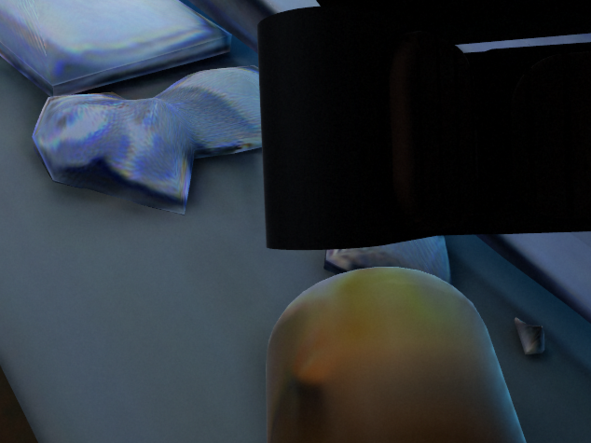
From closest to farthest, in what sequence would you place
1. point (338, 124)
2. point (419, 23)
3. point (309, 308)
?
point (338, 124)
point (419, 23)
point (309, 308)

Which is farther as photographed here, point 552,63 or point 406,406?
point 406,406

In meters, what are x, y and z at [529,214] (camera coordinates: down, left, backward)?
(-0.001, -0.026, -0.069)

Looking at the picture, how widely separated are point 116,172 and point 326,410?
0.173 meters

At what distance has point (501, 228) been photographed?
0.230ft

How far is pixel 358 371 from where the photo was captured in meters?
0.149

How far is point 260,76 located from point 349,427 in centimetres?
10.5

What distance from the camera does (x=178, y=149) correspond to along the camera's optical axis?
0.949ft

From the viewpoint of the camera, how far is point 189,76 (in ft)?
1.102

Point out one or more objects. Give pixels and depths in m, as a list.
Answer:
- tiny scrap (531, 338): 0.245 m
- crumpled white tissue (149, 145): 0.281 m

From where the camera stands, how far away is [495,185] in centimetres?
7.0

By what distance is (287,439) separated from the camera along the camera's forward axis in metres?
0.150

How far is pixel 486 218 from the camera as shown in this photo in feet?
0.235

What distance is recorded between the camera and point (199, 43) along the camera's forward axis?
1.235 ft

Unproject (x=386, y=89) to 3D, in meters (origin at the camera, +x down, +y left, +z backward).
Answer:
(-0.011, -0.008, -0.052)

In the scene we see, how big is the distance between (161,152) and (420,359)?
17.5 centimetres

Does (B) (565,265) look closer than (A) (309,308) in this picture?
No

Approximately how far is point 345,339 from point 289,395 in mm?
21
